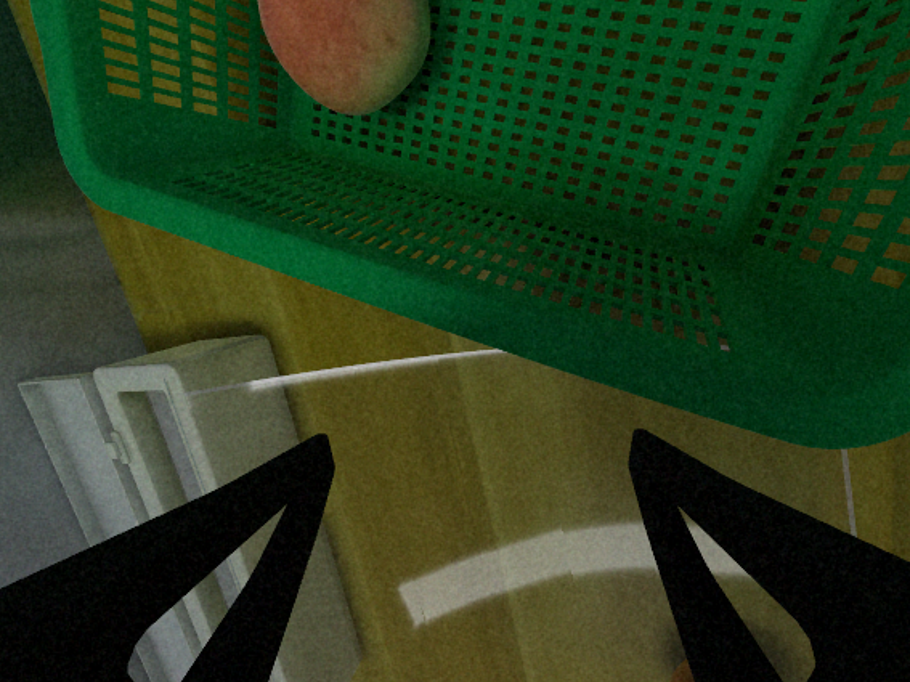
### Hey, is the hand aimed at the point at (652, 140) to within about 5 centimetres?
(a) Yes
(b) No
(b)

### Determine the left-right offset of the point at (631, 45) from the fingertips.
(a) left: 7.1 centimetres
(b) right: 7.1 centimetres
(b)

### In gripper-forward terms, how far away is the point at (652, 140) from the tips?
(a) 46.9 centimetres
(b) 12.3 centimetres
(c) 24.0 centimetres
(b)

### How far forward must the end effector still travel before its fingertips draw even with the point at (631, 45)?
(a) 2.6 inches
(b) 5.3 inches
(b)

